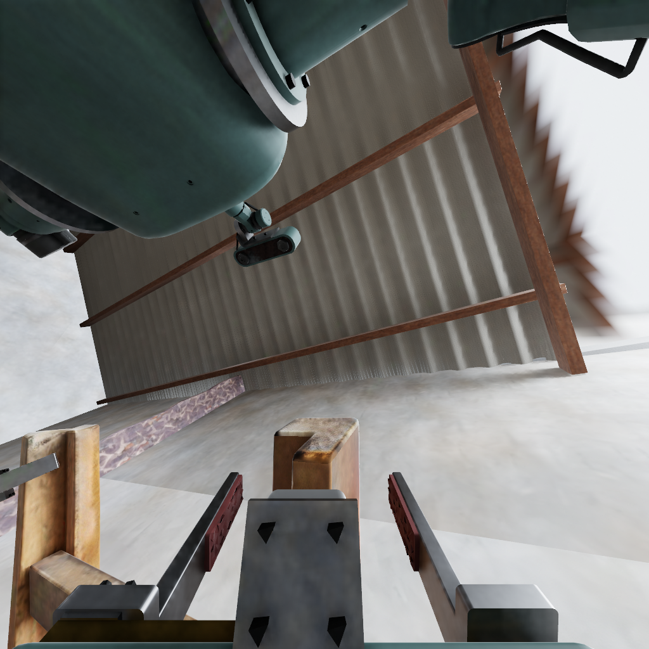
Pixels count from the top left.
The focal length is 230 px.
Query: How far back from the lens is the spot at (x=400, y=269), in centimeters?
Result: ~169.3 centimeters.
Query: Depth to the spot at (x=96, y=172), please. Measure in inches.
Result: ~10.6 inches.
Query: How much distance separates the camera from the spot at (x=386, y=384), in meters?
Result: ~1.647 meters.
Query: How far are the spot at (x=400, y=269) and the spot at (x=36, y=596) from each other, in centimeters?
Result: ~182.1 centimeters.
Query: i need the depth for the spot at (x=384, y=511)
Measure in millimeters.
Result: ~684 millimeters.
